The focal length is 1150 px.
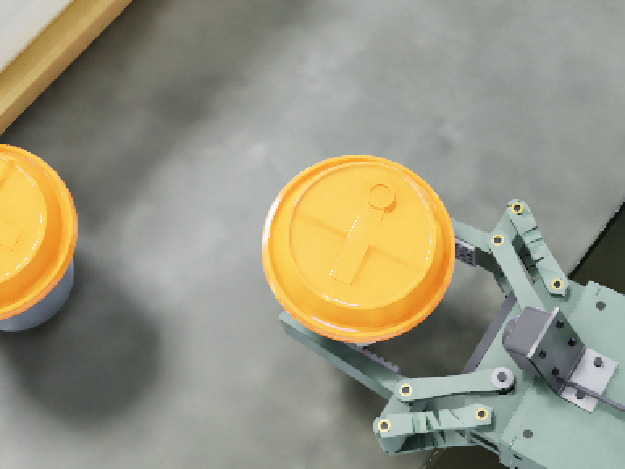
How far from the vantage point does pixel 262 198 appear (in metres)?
0.67

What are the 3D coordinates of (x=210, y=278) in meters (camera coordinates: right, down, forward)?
(-0.058, 0.025, 0.658)

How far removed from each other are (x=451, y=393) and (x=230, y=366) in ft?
0.49

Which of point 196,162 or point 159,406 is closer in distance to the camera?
point 159,406

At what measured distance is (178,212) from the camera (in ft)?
2.20

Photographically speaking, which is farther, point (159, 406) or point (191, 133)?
point (191, 133)

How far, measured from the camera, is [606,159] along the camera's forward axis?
0.69 m

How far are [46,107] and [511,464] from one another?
1.129ft

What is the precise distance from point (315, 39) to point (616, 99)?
18.8cm

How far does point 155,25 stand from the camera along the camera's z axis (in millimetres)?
708

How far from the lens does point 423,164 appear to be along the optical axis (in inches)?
26.90

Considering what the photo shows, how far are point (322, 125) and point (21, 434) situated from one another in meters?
0.25

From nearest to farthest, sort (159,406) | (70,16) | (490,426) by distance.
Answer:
(490,426) < (159,406) < (70,16)

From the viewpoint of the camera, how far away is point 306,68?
0.70 m

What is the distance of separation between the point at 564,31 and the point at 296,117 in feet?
0.58

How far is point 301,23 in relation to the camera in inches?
27.99

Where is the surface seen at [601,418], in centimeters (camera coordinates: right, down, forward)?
(13.2, 8.4, 51.8)

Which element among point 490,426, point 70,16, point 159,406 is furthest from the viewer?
point 70,16

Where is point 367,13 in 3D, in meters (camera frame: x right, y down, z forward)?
(0.034, -0.137, 0.714)

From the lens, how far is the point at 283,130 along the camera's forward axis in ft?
2.26

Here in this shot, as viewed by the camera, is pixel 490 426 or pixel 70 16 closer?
pixel 490 426

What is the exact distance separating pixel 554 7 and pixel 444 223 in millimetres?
234

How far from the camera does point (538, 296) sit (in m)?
0.56
